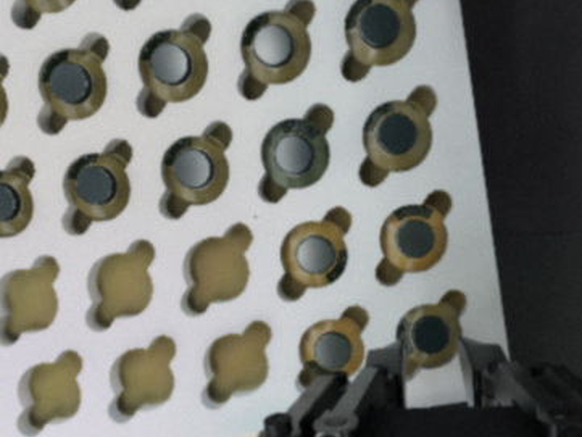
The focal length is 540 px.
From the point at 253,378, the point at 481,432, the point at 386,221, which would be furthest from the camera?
the point at 253,378

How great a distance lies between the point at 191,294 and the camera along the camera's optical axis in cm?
27.3

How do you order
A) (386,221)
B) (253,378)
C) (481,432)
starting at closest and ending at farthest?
(481,432) < (386,221) < (253,378)

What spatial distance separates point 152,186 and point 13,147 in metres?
0.07

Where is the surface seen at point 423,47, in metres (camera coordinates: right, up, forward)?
(0.059, 0.074, 0.234)

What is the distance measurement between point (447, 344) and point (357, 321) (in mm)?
44

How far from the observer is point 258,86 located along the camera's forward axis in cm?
25.9

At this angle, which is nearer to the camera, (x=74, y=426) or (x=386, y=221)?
(x=386, y=221)

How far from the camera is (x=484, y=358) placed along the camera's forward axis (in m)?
0.17

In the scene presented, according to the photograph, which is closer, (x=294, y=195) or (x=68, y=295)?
(x=294, y=195)

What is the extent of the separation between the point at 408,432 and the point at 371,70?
16.3 cm

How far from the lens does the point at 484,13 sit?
55.3 centimetres

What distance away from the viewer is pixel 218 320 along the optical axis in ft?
0.86

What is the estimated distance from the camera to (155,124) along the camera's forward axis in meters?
0.26

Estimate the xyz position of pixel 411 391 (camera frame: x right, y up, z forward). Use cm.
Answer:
(5.8, -8.2, 24.5)

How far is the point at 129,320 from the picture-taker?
0.27 m

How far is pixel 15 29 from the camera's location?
271 millimetres

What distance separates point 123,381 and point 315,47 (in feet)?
0.61

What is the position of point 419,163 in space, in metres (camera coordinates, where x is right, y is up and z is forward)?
(0.061, 0.025, 0.246)

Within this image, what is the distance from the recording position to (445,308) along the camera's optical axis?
0.24 m

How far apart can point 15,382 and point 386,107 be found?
0.726 ft

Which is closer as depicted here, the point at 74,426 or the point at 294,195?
the point at 294,195

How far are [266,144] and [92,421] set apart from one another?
0.16 meters
